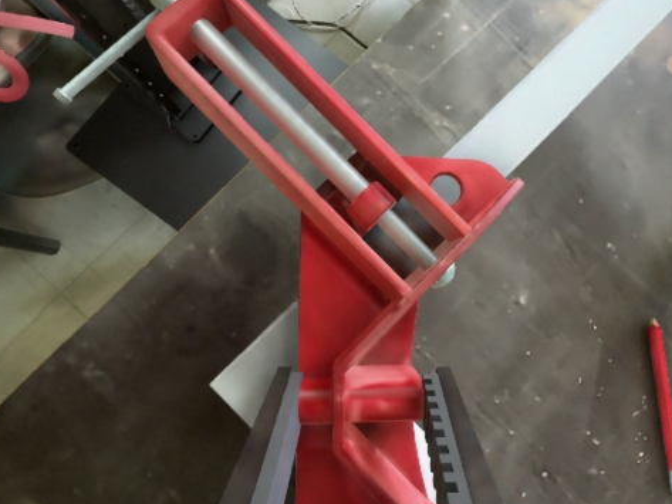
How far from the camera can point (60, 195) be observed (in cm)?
115.2

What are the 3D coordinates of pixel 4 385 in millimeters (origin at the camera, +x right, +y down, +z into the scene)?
(-883, 359, 1117)

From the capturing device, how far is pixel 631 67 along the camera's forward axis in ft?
0.799

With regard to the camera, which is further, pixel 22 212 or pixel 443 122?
pixel 22 212

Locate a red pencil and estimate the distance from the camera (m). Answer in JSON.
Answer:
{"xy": [662, 379], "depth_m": 0.222}

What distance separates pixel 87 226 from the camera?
1.145 meters

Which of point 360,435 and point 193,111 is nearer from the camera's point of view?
point 360,435

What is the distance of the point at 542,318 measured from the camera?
23.2 cm

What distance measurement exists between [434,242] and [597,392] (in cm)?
20.3

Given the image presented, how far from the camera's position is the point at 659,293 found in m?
0.232

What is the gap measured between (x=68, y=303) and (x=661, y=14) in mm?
1336

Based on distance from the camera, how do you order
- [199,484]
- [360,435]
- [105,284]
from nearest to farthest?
[360,435] → [199,484] → [105,284]

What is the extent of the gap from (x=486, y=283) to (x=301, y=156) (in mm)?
142

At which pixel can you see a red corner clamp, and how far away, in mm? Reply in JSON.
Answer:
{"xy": [368, 481], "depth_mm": 88}

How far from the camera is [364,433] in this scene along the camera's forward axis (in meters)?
0.111

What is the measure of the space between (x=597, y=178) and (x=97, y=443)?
349 mm

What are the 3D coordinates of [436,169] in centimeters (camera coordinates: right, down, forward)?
(2.9, -2.3, 10.3)

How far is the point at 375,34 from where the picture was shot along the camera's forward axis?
3.858 ft

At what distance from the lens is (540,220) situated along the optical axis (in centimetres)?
23.7
